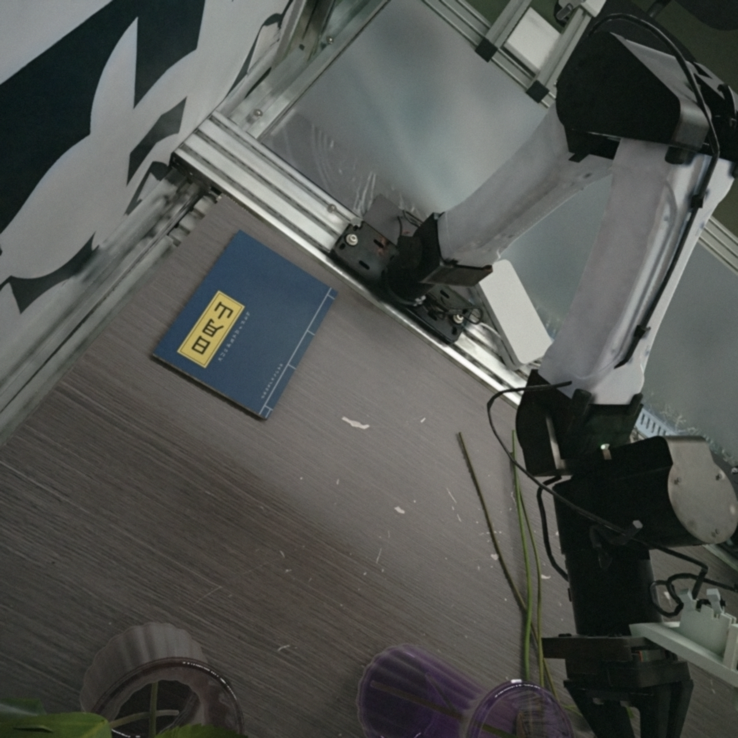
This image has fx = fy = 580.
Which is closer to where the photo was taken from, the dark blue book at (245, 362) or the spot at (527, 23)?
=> The dark blue book at (245, 362).
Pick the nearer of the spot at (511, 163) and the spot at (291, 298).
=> The spot at (511, 163).
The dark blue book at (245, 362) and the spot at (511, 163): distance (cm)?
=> Approx. 34.0 centimeters.
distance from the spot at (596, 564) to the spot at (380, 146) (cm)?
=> Approx. 63.1 centimeters.
